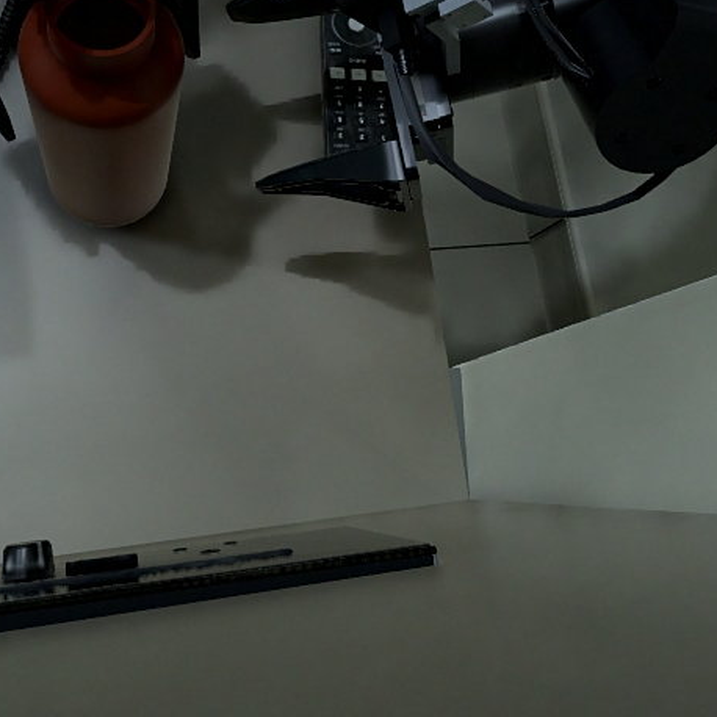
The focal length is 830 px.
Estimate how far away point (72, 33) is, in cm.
40.7
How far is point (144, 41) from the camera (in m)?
0.33
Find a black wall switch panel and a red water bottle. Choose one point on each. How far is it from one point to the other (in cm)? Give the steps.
Black wall switch panel: pixel (132, 587), depth ≈ 23.6 cm
Red water bottle: pixel (116, 143), depth ≈ 37.5 cm
Difference across the image ≈ 15.1 cm
Depth difference = 37.5 - 23.6 = 13.9 cm
Total distance = √(difference across the image² + depth difference²) = √(15.1² + 13.9²) = 20.5 cm
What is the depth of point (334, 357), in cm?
50.5
